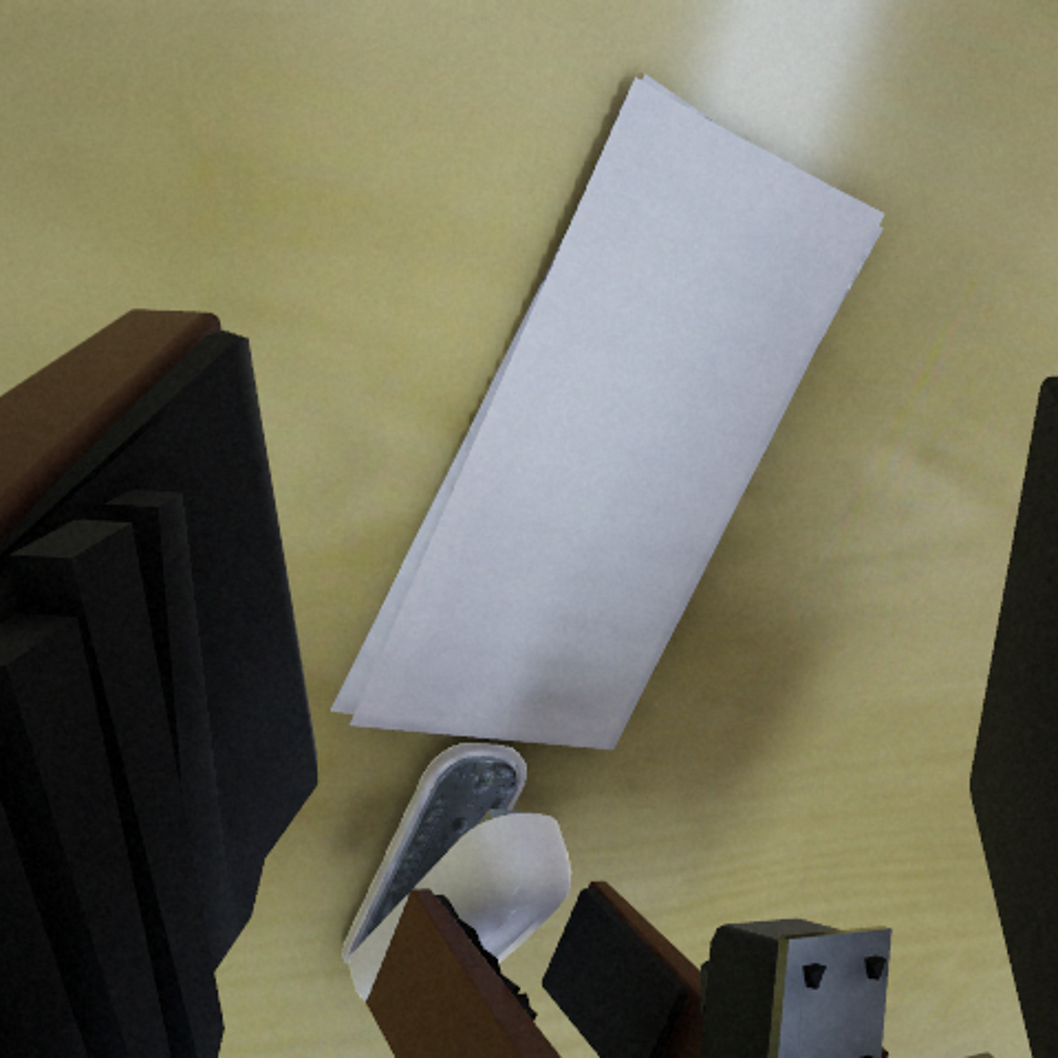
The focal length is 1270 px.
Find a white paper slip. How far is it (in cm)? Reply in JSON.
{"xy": [618, 545], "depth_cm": 27.2}
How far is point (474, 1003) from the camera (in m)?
0.22
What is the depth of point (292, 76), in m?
0.20
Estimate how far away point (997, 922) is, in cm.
47.2
